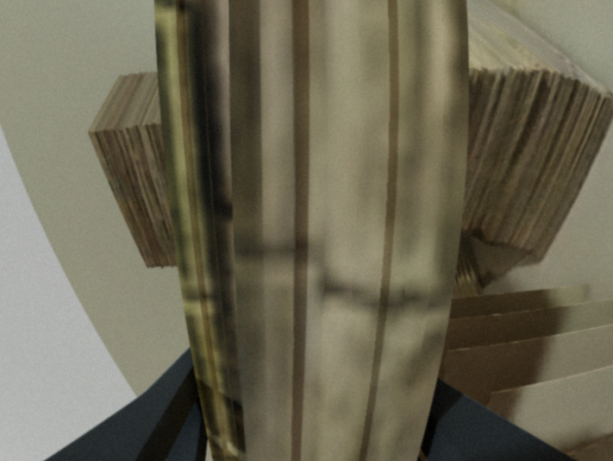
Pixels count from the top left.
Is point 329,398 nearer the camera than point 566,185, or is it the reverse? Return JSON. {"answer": "point 329,398"}
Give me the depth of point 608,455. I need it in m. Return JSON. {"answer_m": 0.109}
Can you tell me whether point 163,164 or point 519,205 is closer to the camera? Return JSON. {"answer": "point 519,205"}
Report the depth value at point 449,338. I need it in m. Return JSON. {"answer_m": 0.266}
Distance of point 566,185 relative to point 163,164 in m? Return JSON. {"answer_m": 0.532}
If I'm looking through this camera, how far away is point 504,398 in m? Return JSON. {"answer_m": 0.159}
